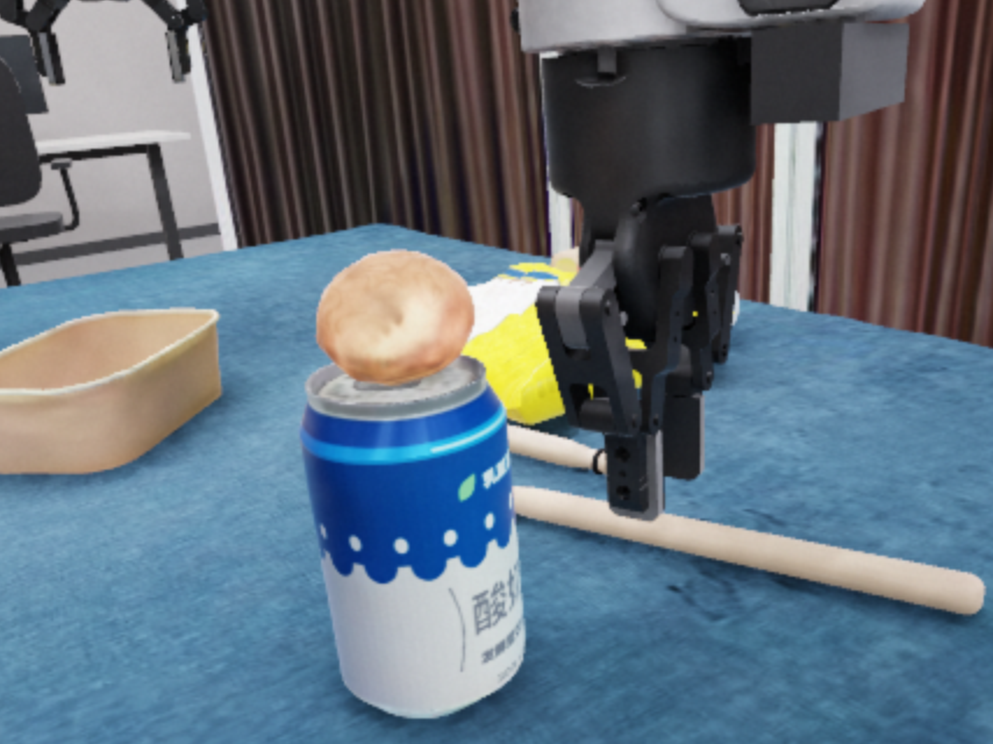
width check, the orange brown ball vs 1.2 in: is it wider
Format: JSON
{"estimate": true}
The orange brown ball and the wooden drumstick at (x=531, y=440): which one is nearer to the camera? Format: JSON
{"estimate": "orange brown ball"}
